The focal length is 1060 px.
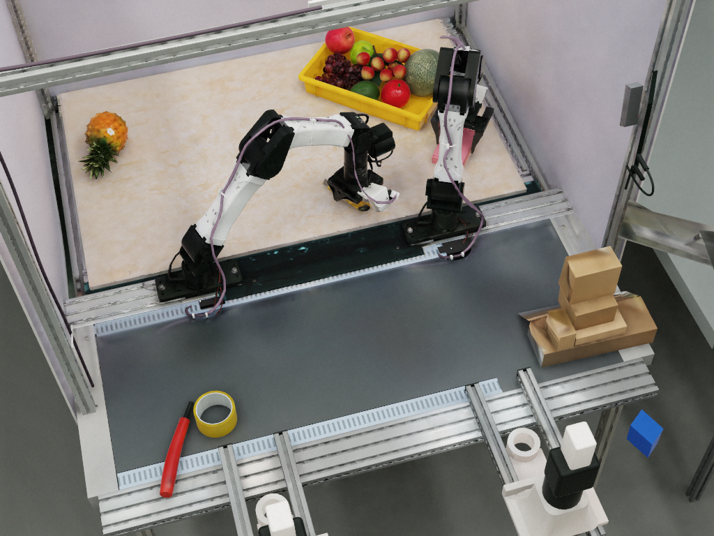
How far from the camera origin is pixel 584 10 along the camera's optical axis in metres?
2.327

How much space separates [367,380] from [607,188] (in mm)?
699

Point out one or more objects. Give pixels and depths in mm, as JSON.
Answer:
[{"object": "cardboard box", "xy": [639, 324], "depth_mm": 2359}, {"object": "flat carton", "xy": [602, 333], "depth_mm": 2320}]

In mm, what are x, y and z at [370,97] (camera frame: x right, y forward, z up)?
(36, 2855, 458)

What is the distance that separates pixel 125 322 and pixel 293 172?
0.601 m

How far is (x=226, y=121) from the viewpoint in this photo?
2.872 metres

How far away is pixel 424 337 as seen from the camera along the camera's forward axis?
95.25 inches

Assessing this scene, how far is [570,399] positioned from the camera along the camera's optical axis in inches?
90.97

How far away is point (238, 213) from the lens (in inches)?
94.40

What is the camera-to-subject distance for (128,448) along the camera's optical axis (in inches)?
89.06

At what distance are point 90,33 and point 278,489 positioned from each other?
54.67 inches

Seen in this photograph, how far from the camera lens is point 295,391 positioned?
2340 millimetres

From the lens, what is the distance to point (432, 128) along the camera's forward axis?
2724 millimetres

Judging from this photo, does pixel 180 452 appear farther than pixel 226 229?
No

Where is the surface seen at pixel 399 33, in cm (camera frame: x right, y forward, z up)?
(12.2, 308.2, 68.0)

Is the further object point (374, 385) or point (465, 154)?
point (465, 154)

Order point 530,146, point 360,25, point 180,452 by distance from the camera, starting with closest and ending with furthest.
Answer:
point 180,452, point 530,146, point 360,25

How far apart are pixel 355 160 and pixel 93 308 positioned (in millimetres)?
709
